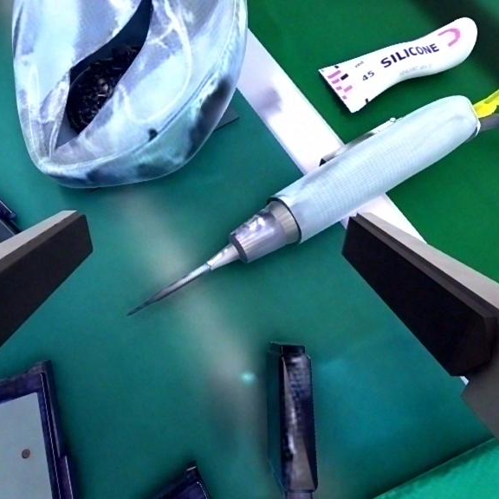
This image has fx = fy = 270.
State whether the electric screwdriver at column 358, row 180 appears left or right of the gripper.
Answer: Going by the photo, right.
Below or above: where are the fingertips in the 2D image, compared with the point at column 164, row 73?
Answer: In the 2D image, the fingertips are below the point at column 164, row 73.
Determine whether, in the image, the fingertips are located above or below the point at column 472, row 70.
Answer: In the image, the fingertips are below the point at column 472, row 70.
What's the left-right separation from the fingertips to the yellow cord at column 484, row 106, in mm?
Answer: Just about 181 mm to the right.
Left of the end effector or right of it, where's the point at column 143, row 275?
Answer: left
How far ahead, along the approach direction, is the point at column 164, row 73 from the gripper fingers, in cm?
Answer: About 10 cm, forward only.
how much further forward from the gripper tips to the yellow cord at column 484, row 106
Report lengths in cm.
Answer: 13 cm ahead.
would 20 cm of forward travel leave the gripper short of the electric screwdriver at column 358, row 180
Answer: nope
